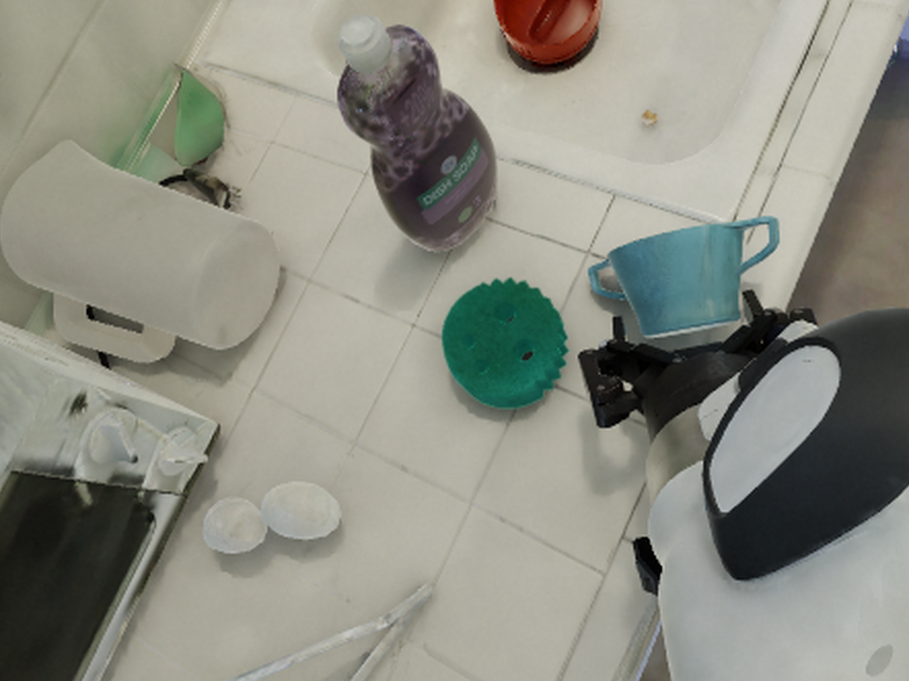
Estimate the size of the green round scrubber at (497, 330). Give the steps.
Actual span ≈ 10.1 cm
Opposite edges: (471, 288), (540, 399)
Apparent span = √((540 - 471)² + (399 - 288)²) = 131 px
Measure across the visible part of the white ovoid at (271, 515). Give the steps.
Actual span ≈ 10.7 cm
Opposite edges: (204, 528), (336, 503)
Apparent span = √((336 - 204)² + (528 - 503)²) = 134 px
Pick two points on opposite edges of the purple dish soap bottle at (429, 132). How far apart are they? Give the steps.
Actual span ≈ 8.4 cm
Opposite edges: (370, 162), (472, 111)
Apparent span = √((472 - 370)² + (162 - 111)²) = 114 px
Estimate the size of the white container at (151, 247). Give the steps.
Actual span ≈ 22.7 cm
Opposite edges: (2, 211), (259, 322)
Apparent span = √((259 - 2)² + (322 - 211)²) = 280 px
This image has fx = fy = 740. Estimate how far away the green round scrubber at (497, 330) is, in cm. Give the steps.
Distance = focal length × actual span / apparent span = 740 × 10.1 / 131 = 57.1 cm
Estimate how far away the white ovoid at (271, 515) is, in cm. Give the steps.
Distance = focal length × actual span / apparent span = 740 × 10.7 / 134 = 59.1 cm
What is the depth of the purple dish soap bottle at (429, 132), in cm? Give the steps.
Distance = focal length × actual span / apparent span = 740 × 8.4 / 114 = 54.5 cm
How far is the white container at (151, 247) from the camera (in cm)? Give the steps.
Distance = focal length × actual span / apparent span = 740 × 22.7 / 280 = 60.0 cm
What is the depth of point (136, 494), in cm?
56.5
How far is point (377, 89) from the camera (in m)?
0.443
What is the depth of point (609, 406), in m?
0.463
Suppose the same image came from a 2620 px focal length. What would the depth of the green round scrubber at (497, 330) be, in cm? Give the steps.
Distance = focal length × actual span / apparent span = 2620 × 10.1 / 131 = 202.0 cm
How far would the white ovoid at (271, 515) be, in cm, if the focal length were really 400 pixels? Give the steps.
Distance = focal length × actual span / apparent span = 400 × 10.7 / 134 = 31.9 cm
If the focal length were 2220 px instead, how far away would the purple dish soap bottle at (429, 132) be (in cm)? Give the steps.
Distance = focal length × actual span / apparent span = 2220 × 8.4 / 114 = 163.6 cm
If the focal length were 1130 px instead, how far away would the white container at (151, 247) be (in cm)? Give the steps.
Distance = focal length × actual span / apparent span = 1130 × 22.7 / 280 = 91.6 cm
